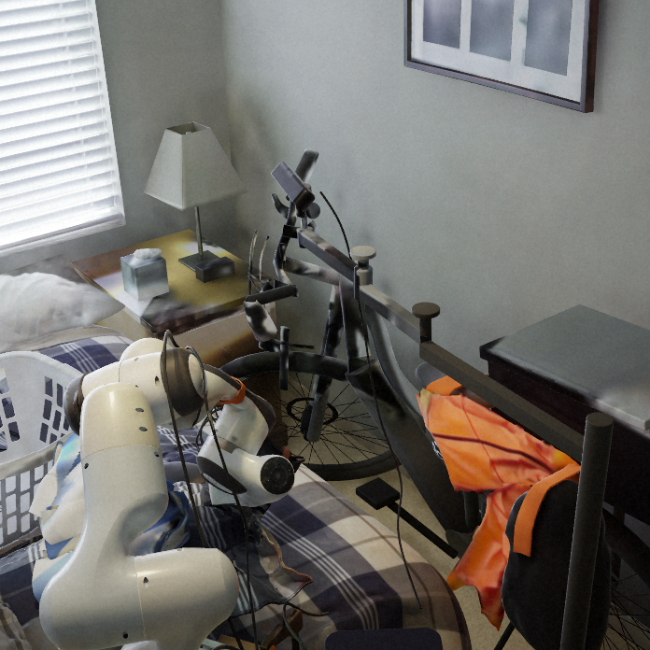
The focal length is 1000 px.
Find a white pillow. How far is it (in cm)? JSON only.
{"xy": [21, 300], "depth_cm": 304.8}
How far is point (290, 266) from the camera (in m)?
2.620
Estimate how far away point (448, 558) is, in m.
3.024
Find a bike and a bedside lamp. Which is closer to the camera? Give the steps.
Bike: pixel (581, 373), depth ≈ 201.8 cm
Bedside lamp: pixel (204, 177), depth ≈ 317.6 cm
Compare the depths: 201.8 < 317.6
Closer to the camera: bike
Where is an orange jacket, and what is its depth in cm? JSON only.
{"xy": [510, 457], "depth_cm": 203.5}
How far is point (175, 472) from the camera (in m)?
2.132
